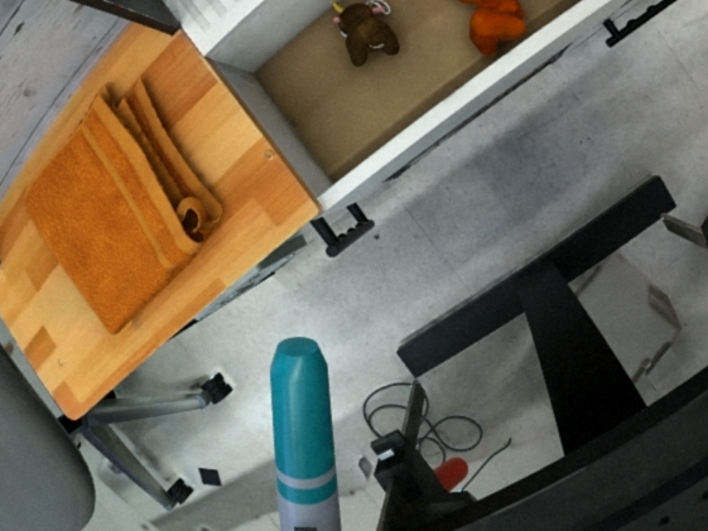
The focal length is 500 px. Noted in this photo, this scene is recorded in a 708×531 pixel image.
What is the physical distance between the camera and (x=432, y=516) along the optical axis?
10.32 inches

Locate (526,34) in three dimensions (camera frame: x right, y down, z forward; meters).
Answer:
(0.151, -0.201, 0.383)

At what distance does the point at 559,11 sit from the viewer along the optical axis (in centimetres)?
36.9

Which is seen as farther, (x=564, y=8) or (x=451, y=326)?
(x=451, y=326)

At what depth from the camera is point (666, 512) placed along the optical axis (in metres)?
0.196

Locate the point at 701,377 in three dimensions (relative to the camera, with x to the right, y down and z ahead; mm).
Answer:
(174, 57, 203)

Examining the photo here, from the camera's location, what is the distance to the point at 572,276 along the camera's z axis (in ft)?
2.774

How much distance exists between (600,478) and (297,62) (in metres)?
0.425

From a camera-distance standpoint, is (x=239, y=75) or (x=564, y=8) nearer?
(x=564, y=8)

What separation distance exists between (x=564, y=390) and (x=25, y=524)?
0.929 m

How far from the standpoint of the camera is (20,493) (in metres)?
0.674

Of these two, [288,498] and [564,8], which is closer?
[288,498]

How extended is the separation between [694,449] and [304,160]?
1.197ft

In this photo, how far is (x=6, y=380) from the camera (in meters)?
0.643

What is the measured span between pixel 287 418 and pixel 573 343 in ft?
1.685

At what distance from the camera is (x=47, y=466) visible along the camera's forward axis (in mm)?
631

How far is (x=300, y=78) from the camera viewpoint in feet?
1.483
